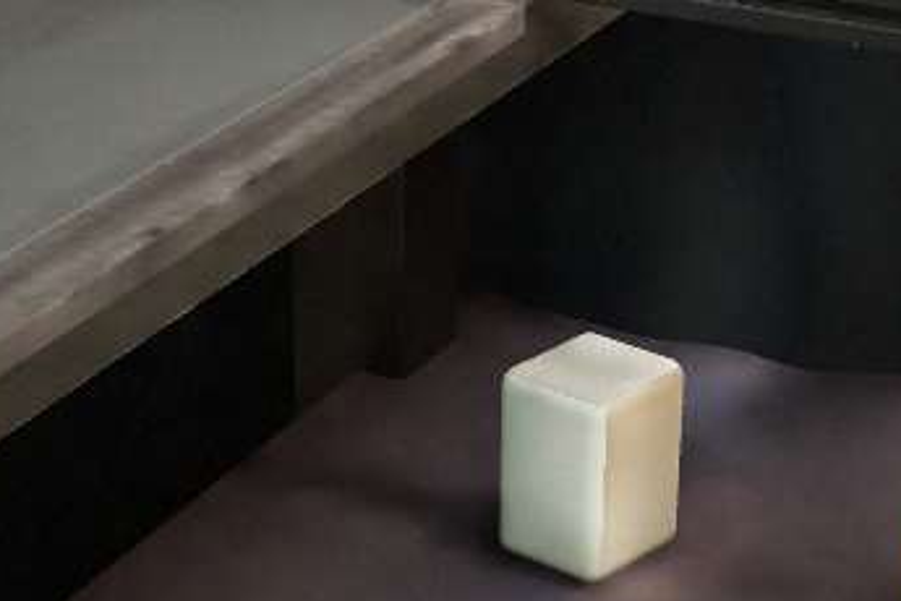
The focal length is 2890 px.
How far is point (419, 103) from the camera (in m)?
0.85
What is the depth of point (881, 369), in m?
1.15
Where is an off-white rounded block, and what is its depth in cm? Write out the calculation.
Position in the image: (575, 463)
Opposite edges: (582, 579), (595, 334)
Apparent span = √((595 - 582)² + (579 - 334)²) = 245 px
Actual span ≈ 8.5 cm
Depth = focal length · actual span / apparent span = 2890 · 8.5 / 245 = 100.3 cm
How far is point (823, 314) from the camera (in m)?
1.14
